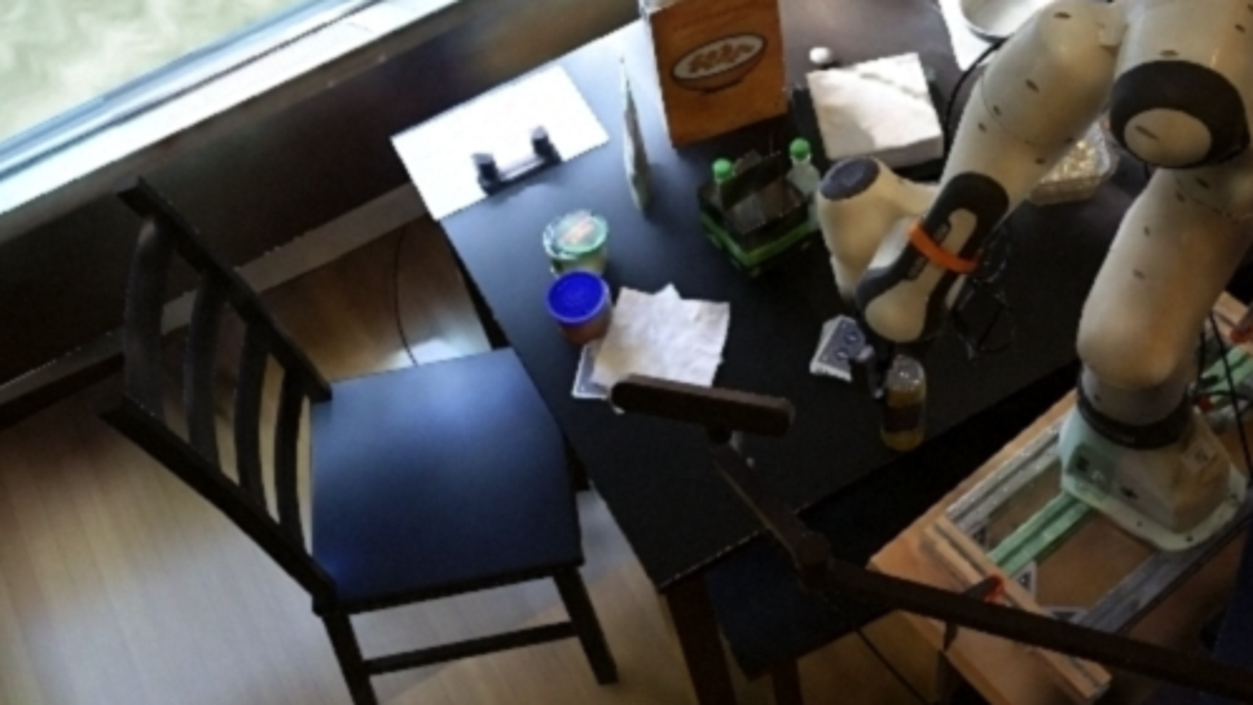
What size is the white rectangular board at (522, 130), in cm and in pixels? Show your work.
Physical size ~ 29.9 cm
Edges: (414, 181), (583, 103)
Size in pixels = sqrt((583 - 414)**2 + (181 - 103)**2) = 186 px
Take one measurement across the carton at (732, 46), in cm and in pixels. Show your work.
Physical size ~ 20.2 cm
Edges: (652, 63), (782, 37)
Size in pixels = sqrt((782 - 652)**2 + (63 - 37)**2) = 133 px
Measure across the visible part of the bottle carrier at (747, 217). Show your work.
Physical size ~ 15.5 cm
Edges: (709, 240), (798, 188)
Size in pixels = sqrt((798 - 709)**2 + (240 - 188)**2) = 103 px
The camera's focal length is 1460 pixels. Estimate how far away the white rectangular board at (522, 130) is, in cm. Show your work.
Distance = focal length * physical size / size in pixels = 1460 * 29.9 / 186 = 234.7 cm
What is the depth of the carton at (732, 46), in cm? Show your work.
Distance = focal length * physical size / size in pixels = 1460 * 20.2 / 133 = 221.7 cm
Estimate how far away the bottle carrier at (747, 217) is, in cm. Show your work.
Distance = focal length * physical size / size in pixels = 1460 * 15.5 / 103 = 219.7 cm
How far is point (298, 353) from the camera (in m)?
2.324
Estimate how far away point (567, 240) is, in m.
2.110
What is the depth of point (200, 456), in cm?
189.7
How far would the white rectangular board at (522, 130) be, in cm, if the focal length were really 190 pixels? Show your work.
Distance = focal length * physical size / size in pixels = 190 * 29.9 / 186 = 30.5 cm
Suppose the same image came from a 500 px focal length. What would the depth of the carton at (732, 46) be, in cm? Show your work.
Distance = focal length * physical size / size in pixels = 500 * 20.2 / 133 = 75.9 cm
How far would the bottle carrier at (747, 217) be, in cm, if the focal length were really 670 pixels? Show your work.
Distance = focal length * physical size / size in pixels = 670 * 15.5 / 103 = 100.8 cm
